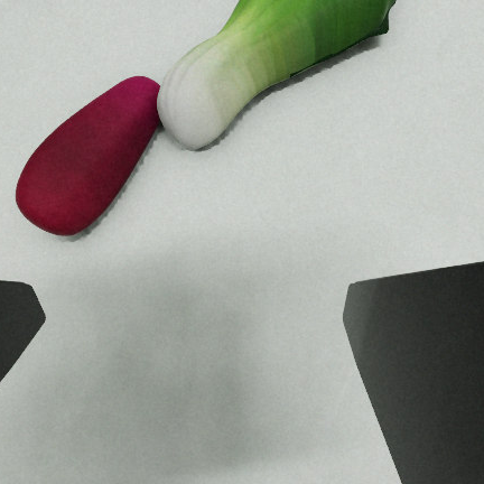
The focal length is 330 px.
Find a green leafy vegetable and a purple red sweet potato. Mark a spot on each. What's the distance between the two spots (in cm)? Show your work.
Green leafy vegetable: pixel (247, 62), depth: about 18.5 cm
Purple red sweet potato: pixel (95, 145), depth: about 18.1 cm
Offset across the image: about 9.5 cm
Depth offset = 18.5 - 18.1 = 0.4 cm
Straight-line distance = sqrt(offset across the image^2 + depth offset^2) = sqrt(9.5^2 + 0.4^2) = 9.5 cm
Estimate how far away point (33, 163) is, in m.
0.17
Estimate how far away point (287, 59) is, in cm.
19.1
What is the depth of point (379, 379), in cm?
6.0
